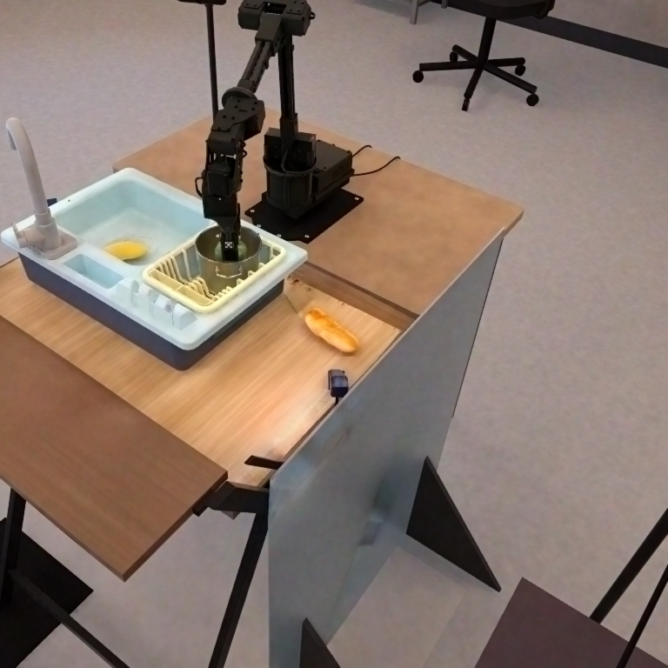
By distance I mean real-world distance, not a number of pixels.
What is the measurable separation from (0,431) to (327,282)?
0.56 m

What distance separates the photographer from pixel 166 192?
1.14m

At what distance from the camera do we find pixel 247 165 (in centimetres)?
151.7

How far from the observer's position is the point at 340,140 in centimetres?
162.7

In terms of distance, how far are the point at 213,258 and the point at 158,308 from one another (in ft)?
0.63

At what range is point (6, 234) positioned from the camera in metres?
1.03

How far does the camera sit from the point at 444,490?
1.47 metres

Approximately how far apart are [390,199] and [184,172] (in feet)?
1.47

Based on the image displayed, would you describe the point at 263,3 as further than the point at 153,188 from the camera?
No

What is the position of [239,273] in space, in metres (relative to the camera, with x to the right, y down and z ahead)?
(-0.138, -0.088, 1.006)

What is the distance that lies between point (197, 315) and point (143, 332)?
0.08 m

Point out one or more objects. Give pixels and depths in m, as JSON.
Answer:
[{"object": "yellow dish rack", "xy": [209, 306], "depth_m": 0.932}, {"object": "faucet spout", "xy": [48, 224], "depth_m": 0.974}]

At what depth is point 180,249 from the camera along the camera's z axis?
102.2 cm

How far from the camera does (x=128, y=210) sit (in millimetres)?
1196

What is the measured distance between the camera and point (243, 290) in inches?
38.34

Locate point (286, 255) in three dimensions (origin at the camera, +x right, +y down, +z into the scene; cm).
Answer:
(-7.2, -11.9, 103.9)

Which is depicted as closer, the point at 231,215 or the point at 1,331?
the point at 1,331

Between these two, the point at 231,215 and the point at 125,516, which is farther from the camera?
the point at 231,215
